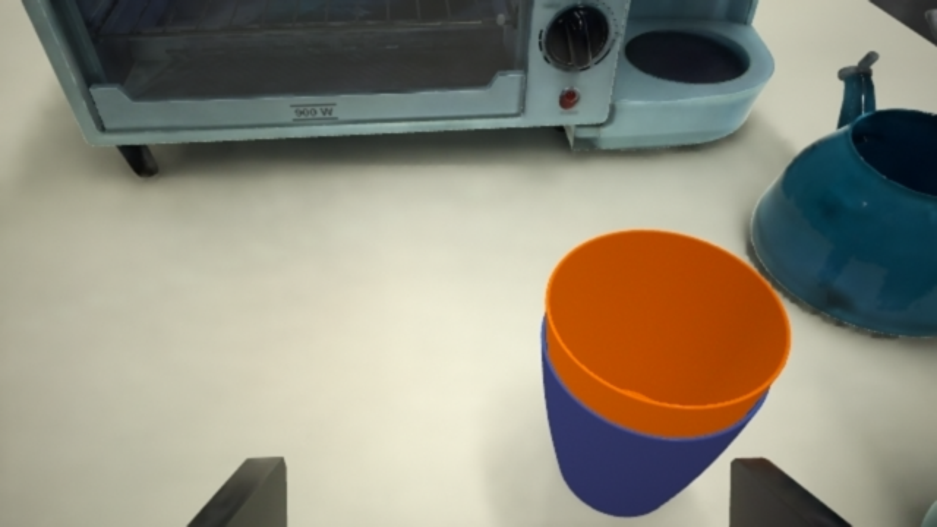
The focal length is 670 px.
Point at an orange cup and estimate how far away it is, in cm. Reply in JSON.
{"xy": [621, 308], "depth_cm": 26.7}
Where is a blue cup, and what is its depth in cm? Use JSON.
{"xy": [653, 464], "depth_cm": 21.6}
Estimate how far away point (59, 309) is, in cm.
34.5
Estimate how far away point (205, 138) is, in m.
0.402
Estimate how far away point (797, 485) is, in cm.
11.3
